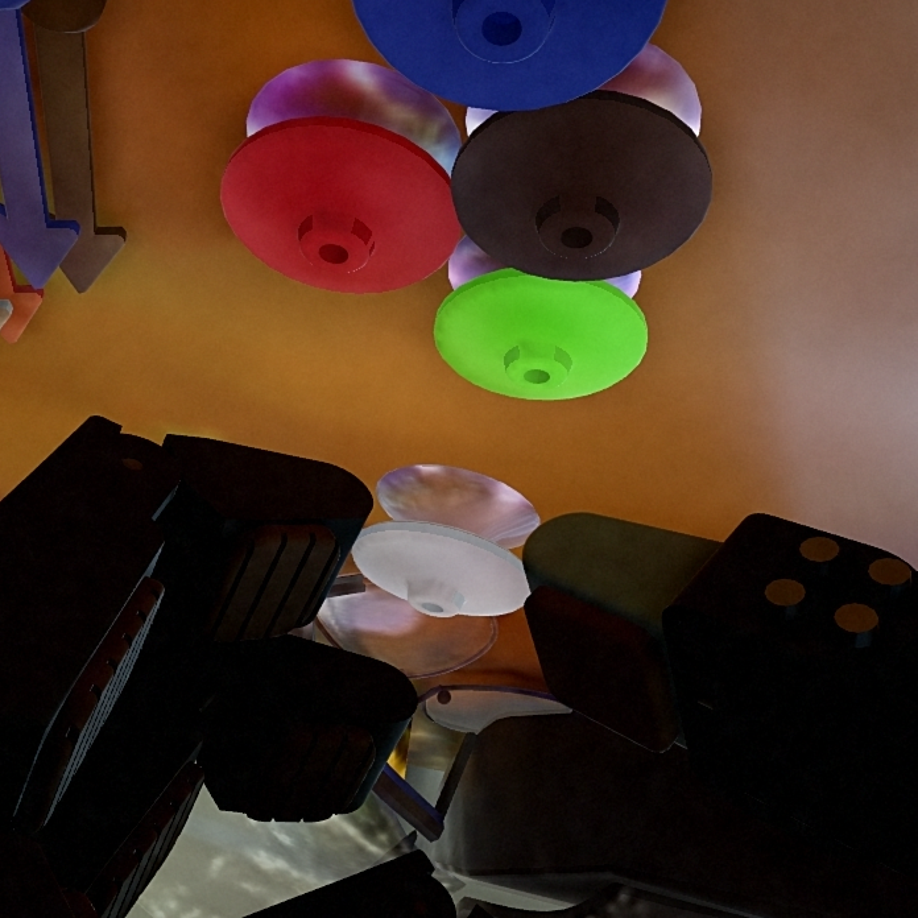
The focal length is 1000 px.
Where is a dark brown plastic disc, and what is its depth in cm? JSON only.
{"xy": [544, 202], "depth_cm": 9.2}
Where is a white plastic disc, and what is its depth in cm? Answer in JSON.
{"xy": [462, 513], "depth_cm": 13.0}
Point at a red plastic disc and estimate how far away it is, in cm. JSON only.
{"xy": [325, 187], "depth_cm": 9.5}
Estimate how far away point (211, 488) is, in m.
0.116
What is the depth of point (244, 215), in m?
0.101
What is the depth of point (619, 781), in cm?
25.3
